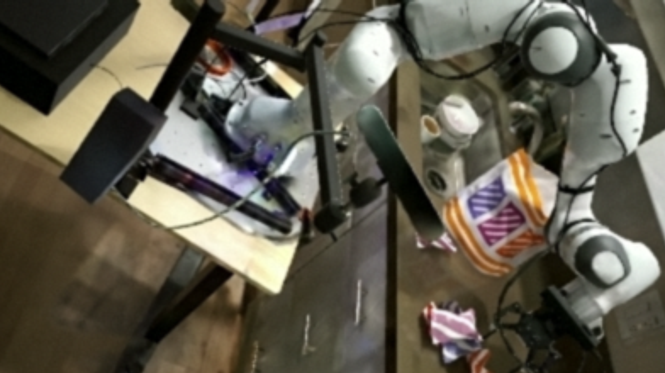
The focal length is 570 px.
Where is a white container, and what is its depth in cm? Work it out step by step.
Pixel: (460, 111)
Opposite edges: (447, 96), (467, 137)
Span in the image = √((467 - 447)² + (137 - 96)²) = 46 px
Real span ≈ 17.3 cm
Distance from the camera = focal length × real span / span in the image = 570 × 17.3 / 46 = 214.4 cm
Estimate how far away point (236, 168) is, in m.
1.292
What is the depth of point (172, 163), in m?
1.153
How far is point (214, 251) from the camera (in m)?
1.160
